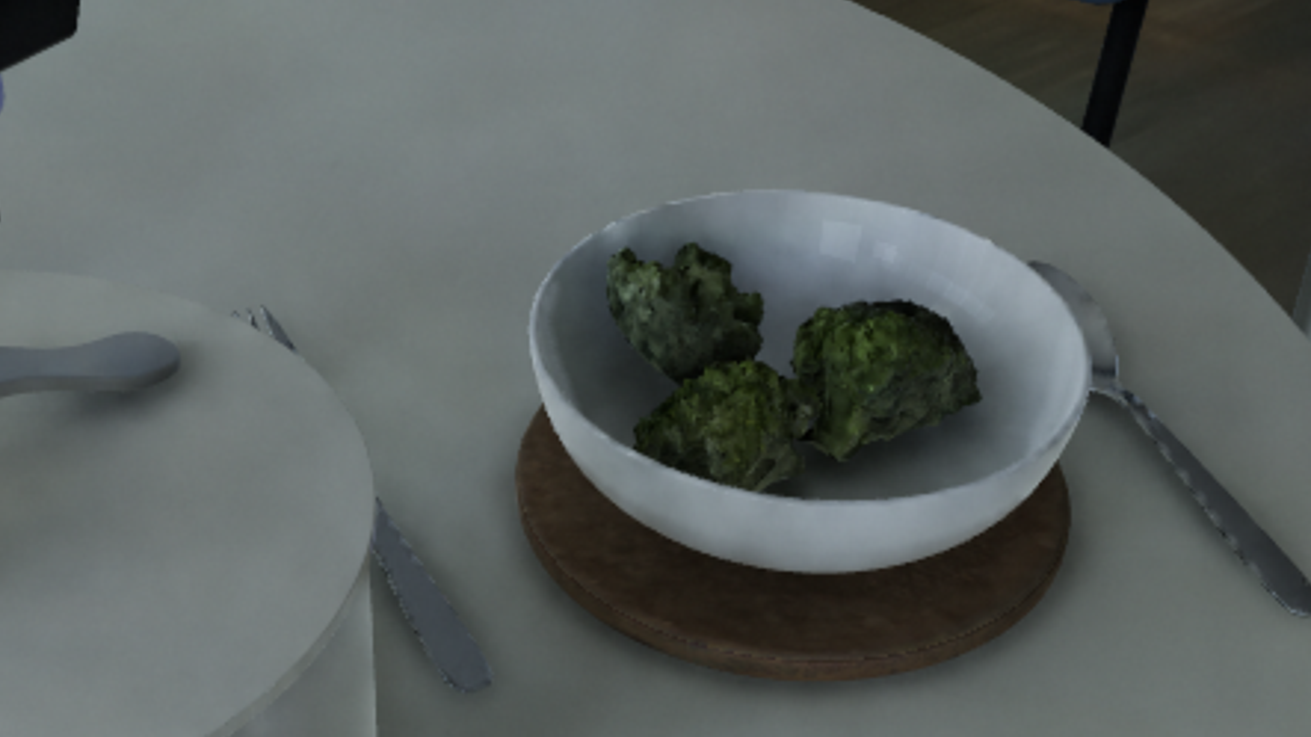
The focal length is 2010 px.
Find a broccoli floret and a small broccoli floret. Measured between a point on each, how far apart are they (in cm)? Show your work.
Broccoli floret: pixel (661, 309), depth ≈ 63.6 cm
Small broccoli floret: pixel (865, 365), depth ≈ 63.1 cm
Offset in the image plane ≈ 6.7 cm
Depth offset = 63.6 - 63.1 = 0.5 cm
Distance = sqrt(offset in the image plane^2 + depth offset^2) = sqrt(6.7^2 + 0.5^2) = 6.7 cm
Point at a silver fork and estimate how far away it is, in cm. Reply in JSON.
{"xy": [439, 614], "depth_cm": 61.0}
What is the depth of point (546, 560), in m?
0.631
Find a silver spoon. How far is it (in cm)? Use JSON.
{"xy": [1197, 480], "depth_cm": 68.9}
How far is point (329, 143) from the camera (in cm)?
83.9
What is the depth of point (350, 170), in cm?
82.3
